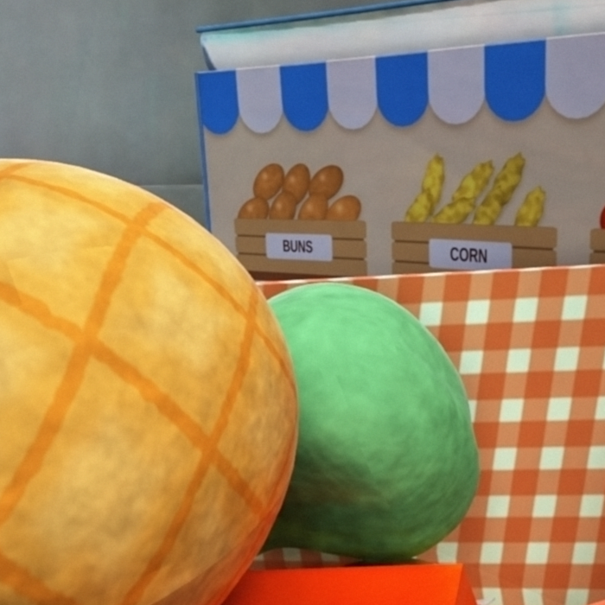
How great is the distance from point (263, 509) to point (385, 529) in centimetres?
6.2

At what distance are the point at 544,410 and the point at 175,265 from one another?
147 millimetres

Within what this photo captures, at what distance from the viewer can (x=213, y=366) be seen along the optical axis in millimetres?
124

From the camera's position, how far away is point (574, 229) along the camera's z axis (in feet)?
0.89

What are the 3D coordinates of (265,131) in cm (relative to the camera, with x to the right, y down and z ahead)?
(-1.3, -5.9, 32.6)

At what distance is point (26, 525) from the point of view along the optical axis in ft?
0.35

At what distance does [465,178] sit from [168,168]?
0.43 metres

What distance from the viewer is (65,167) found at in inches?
5.44

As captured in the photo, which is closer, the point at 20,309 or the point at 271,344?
the point at 20,309

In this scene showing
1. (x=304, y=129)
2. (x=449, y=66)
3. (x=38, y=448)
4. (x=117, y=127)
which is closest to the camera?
(x=38, y=448)

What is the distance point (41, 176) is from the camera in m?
0.13

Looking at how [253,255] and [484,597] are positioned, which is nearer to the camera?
[484,597]

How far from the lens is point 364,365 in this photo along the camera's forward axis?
0.597 ft

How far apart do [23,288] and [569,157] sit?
193 millimetres

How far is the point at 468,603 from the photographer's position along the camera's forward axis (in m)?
0.16

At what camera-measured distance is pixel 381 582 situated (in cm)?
16.4

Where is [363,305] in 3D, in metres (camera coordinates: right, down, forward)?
(0.013, 0.001, 0.196)

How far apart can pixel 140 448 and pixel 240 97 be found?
233 mm

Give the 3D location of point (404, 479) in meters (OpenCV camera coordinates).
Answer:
(0.020, 0.035, 0.182)

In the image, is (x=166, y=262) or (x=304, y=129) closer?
(x=166, y=262)

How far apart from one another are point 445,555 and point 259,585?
10.1 centimetres

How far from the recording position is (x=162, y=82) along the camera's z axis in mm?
672

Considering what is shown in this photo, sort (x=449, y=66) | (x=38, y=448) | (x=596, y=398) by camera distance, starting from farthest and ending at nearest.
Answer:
(x=449, y=66)
(x=596, y=398)
(x=38, y=448)
